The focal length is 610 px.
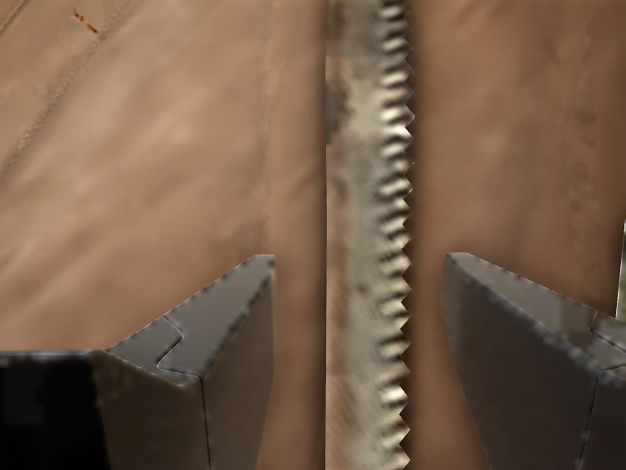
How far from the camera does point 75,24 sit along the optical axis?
16.0 cm

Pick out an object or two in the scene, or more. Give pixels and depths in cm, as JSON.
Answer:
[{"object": "pruning saw", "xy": [359, 46], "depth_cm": 13.8}]

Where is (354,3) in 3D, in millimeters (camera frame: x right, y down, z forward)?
(10, -53, 141)

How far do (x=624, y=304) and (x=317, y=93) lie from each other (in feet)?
0.27

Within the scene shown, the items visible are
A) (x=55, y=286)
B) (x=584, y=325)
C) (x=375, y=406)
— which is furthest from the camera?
(x=55, y=286)

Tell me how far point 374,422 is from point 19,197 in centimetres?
9.9

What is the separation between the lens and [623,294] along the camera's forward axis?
0.11 meters

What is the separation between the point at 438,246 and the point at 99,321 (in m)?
0.08

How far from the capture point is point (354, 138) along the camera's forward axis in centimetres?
13.2

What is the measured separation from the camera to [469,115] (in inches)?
5.54

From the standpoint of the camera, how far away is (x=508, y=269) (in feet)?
0.43

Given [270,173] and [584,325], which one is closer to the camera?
[584,325]

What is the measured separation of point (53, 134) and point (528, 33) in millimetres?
118

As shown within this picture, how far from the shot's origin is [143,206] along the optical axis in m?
0.14

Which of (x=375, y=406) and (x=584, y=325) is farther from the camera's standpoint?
(x=375, y=406)

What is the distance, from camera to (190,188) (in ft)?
0.47

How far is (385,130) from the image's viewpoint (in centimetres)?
13.2

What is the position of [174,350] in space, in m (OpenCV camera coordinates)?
(-0.015, 0.013, 0.068)
